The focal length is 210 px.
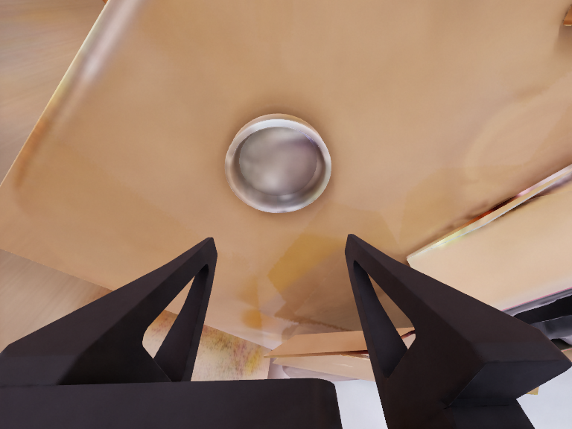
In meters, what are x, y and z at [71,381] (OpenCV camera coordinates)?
(-0.042, 0.033, 0.041)

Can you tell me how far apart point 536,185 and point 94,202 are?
41.7 centimetres

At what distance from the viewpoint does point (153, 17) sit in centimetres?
11.6

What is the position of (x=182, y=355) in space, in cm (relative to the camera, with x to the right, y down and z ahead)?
(-4.3, 5.8, 8.7)

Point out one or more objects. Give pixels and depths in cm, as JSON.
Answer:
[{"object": "round metal container", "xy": [295, 161], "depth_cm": 17.2}]

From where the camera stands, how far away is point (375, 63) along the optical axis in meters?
0.13

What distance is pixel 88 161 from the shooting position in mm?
170

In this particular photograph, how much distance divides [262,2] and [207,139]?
88 mm

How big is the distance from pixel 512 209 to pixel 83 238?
442 mm

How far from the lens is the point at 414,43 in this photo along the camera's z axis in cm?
12.7

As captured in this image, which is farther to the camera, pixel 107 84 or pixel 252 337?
pixel 252 337

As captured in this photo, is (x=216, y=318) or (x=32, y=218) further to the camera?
(x=216, y=318)

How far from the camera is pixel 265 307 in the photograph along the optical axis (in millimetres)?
357

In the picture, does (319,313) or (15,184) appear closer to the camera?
(15,184)

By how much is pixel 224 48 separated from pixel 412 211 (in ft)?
0.71

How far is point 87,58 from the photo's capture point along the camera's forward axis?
126 mm

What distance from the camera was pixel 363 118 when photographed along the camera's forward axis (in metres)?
0.16

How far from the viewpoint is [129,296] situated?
6.2cm
